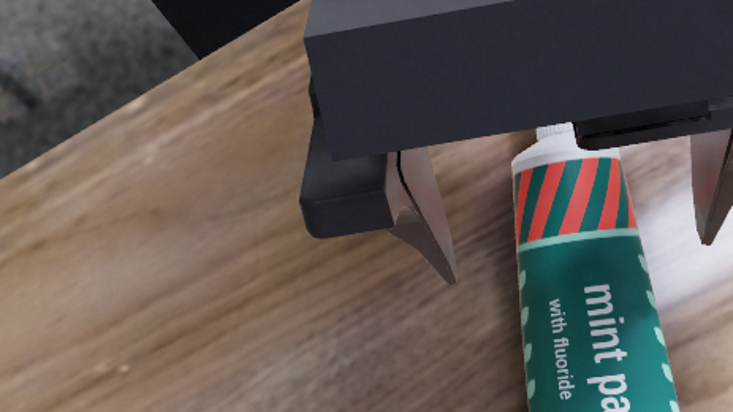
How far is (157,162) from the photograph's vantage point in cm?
51.1

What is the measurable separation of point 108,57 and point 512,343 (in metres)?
1.070

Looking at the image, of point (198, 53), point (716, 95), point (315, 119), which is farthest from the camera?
point (198, 53)

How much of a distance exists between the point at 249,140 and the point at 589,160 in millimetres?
128

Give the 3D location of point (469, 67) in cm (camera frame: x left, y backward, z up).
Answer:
(-1.9, -25.4, 2.5)

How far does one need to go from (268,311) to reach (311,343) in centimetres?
1.9

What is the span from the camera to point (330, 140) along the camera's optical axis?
26.1cm

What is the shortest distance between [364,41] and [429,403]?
0.245m

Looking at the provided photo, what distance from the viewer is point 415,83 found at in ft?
0.838

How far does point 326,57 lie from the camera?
254mm

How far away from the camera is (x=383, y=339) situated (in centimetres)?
48.4

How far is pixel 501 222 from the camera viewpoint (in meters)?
0.487

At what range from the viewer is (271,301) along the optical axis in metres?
0.493

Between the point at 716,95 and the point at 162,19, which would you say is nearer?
the point at 716,95

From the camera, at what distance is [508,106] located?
10.11 inches

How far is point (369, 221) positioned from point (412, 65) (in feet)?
0.245

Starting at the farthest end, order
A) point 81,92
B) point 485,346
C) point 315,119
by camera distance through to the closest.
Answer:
point 81,92 > point 485,346 > point 315,119

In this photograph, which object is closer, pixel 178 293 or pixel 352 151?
pixel 352 151

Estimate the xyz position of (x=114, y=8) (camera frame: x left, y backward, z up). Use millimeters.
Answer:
(266, -1489, 208)

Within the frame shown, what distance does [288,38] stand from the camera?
0.514 m

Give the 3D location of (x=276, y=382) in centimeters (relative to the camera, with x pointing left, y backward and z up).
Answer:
(3.1, -48.6, -6.1)

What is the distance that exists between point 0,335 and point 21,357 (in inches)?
0.45

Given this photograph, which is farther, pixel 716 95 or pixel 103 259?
pixel 103 259
